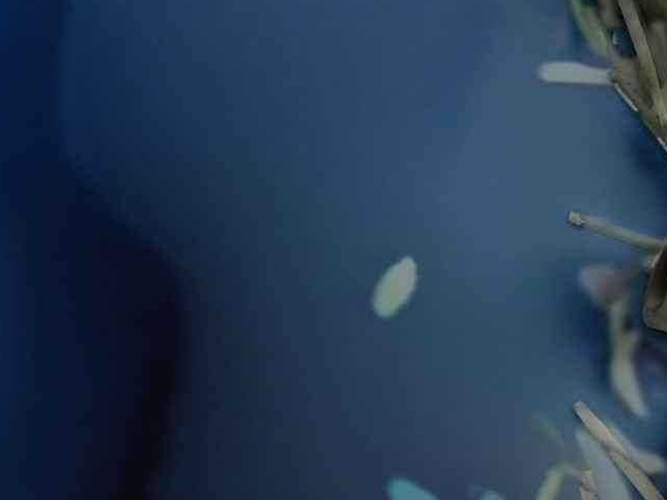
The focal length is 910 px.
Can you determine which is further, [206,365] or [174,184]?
[174,184]

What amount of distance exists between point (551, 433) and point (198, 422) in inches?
3.31

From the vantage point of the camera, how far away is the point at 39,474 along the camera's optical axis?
0.683ft

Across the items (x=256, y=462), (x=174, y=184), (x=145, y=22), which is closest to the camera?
(x=256, y=462)

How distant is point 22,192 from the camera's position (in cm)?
23.9

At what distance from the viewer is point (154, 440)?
21.2cm

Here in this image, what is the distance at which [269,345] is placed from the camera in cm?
22.3

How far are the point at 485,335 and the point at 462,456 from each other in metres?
0.03

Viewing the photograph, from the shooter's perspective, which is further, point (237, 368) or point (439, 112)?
point (439, 112)

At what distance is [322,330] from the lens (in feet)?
0.74

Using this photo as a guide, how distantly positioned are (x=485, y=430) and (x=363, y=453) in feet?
0.10

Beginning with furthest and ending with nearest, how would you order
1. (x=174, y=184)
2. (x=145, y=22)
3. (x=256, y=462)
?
(x=145, y=22), (x=174, y=184), (x=256, y=462)

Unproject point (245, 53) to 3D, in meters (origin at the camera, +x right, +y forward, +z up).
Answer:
(-0.025, 0.260, 0.056)

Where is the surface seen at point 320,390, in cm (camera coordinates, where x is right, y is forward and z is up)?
(-0.3, 21.9, -3.4)

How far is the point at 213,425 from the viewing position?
214 millimetres

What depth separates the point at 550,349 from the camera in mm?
225

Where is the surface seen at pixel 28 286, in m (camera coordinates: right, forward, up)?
(-0.077, 0.228, -0.009)

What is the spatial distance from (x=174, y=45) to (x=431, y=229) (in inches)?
3.61

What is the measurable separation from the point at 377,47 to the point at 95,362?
4.68 inches

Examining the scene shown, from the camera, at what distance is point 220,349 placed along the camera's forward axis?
222 mm

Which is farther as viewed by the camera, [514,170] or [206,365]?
[514,170]

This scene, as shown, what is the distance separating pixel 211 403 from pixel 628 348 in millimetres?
103

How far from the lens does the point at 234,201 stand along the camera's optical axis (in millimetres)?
240
